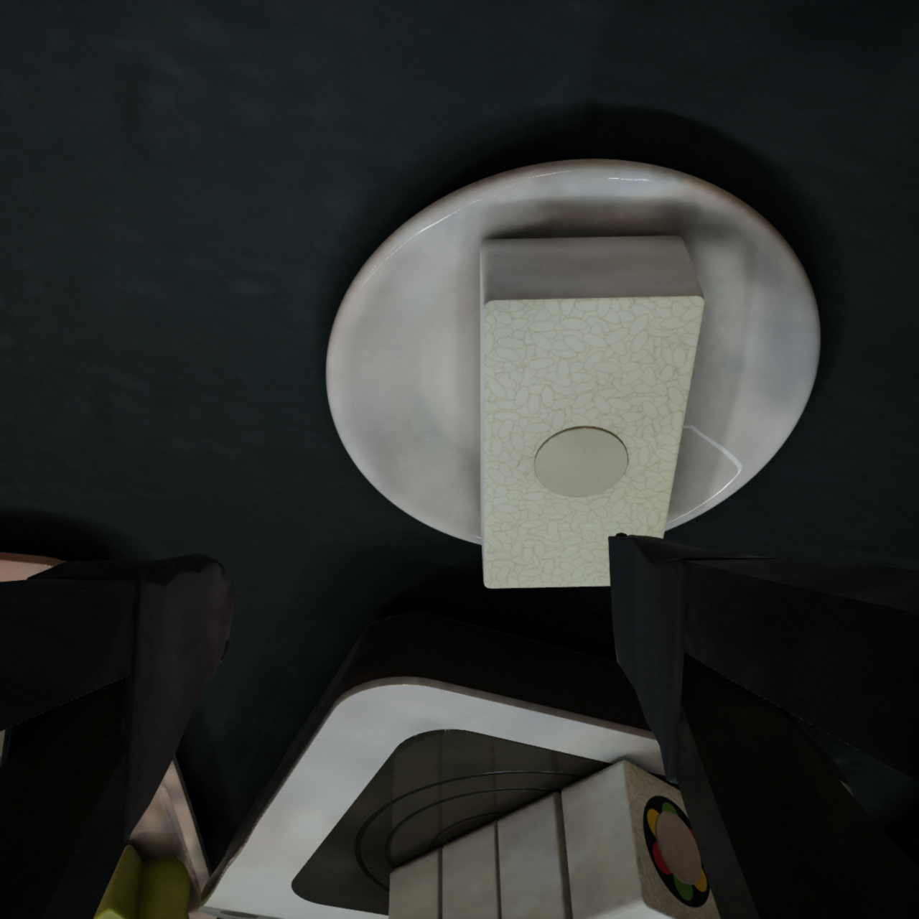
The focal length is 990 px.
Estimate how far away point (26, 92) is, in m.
0.17
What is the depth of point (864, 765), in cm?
33.0
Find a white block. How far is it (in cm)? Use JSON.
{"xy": [579, 383], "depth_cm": 17.6}
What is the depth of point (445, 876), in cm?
27.7
